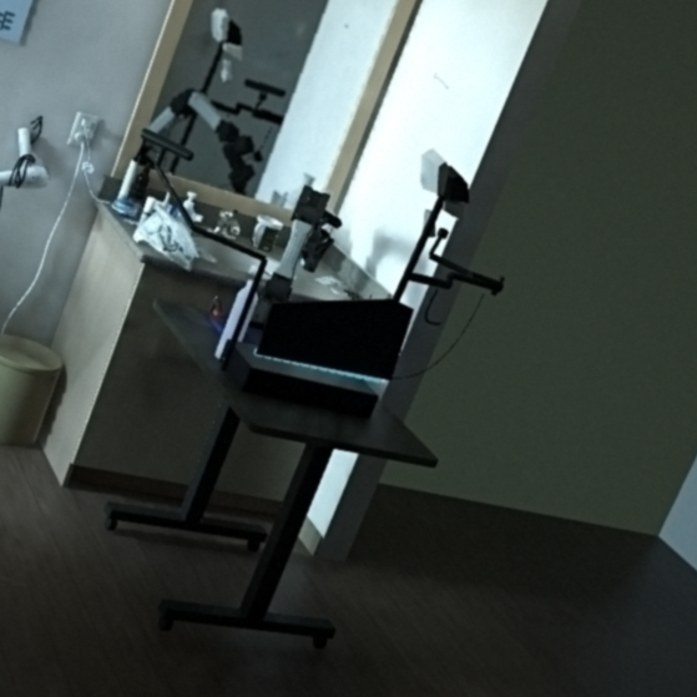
The black rectangular panel at pixel (302, 347) has a depth from the camera of 4.2 metres.
The real-world distance between the spot at pixel (308, 267) and the spot at pixel (301, 218) is approximately 0.4 metres.
The distance from the camera to the spot at pixel (308, 267) is 5.2 metres.
The range from the camera to the trash bin at pixel (20, 367) is 5.0 metres.
